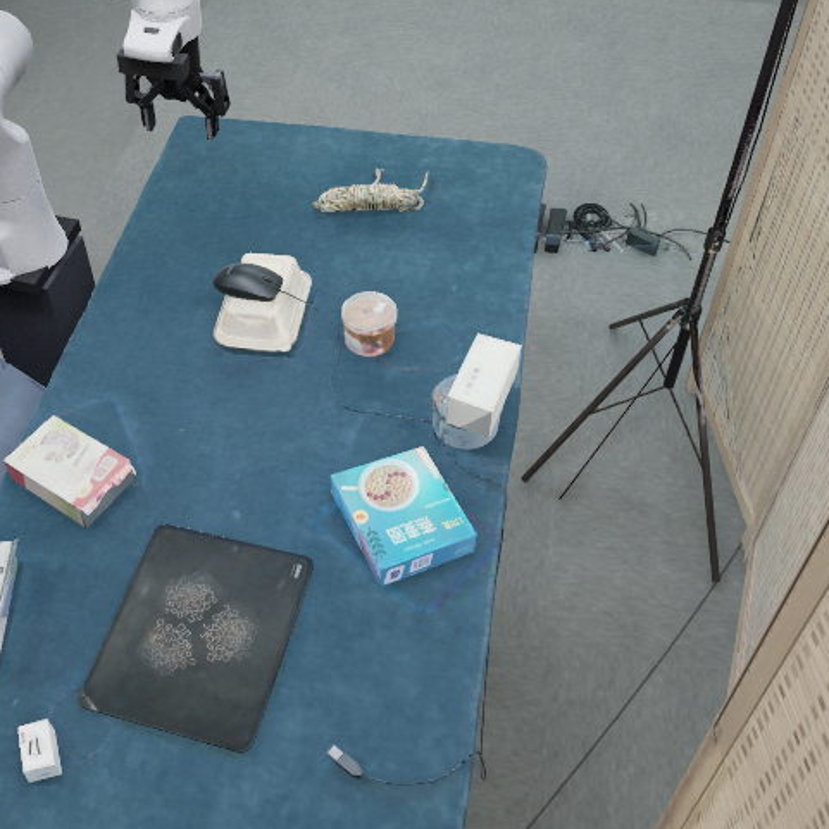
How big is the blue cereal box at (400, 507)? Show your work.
True size: about 16.9 cm
Endpoints: (377, 460), (430, 566)
Apparent size = sqrt((430 - 377)^2 + (566 - 460)^2) = 119 px
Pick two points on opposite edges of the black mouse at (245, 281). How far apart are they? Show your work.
True size: about 10.5 cm
Endpoints: (215, 275), (280, 288)
Apparent size = sqrt((280 - 215)^2 + (288 - 275)^2) = 66 px
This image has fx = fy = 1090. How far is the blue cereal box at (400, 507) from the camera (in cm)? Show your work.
Depth = focal length * true size / apparent size = 1090 * 16.9 / 119 = 154.8 cm
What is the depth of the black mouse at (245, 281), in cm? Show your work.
Depth = focal length * true size / apparent size = 1090 * 10.5 / 66 = 173.4 cm
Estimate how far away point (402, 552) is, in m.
1.412
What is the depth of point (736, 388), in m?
2.326
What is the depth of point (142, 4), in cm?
140.0
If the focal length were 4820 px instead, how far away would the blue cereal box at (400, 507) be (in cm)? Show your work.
Depth = focal length * true size / apparent size = 4820 * 16.9 / 119 = 684.5 cm
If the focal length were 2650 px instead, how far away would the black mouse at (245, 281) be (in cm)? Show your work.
Depth = focal length * true size / apparent size = 2650 * 10.5 / 66 = 421.6 cm
